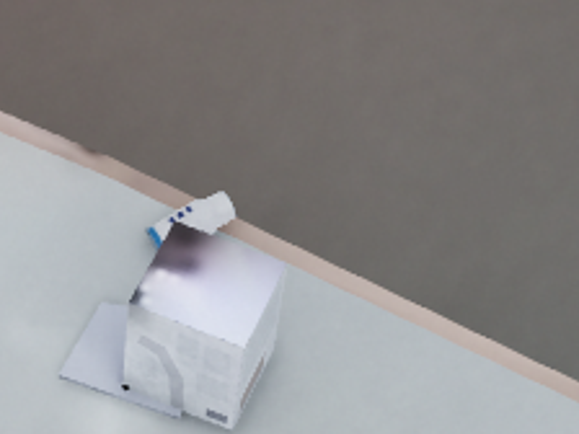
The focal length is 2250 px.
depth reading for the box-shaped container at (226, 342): 2.4 m.
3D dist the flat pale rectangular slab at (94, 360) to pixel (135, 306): 0.2 m.
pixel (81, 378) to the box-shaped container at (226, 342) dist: 0.2 m.
